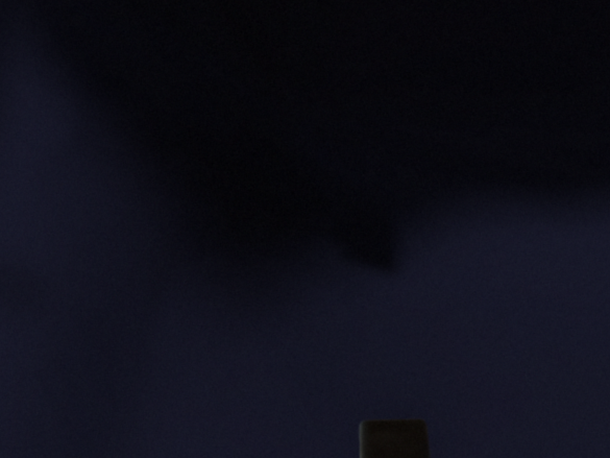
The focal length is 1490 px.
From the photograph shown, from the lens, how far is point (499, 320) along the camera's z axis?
0.22m

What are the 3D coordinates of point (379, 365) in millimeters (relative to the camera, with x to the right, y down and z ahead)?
(11, 21, 227)

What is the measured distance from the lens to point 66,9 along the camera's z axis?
0.777 feet

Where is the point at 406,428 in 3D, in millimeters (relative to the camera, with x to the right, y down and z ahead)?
(11, 21, 158)

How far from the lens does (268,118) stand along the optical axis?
0.21m

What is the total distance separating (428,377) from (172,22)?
0.07m

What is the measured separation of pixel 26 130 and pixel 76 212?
0.02m

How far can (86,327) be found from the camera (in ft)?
0.82

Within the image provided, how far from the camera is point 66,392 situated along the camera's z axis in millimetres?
255

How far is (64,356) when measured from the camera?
0.26 m

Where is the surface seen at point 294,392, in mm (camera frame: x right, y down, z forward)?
(-2, 25, 230)

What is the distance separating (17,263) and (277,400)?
60 millimetres

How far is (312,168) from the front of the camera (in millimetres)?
206

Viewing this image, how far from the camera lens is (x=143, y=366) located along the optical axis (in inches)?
9.37

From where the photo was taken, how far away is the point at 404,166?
0.20m

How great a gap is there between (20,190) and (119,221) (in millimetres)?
24

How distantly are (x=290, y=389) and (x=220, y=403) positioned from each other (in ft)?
0.04
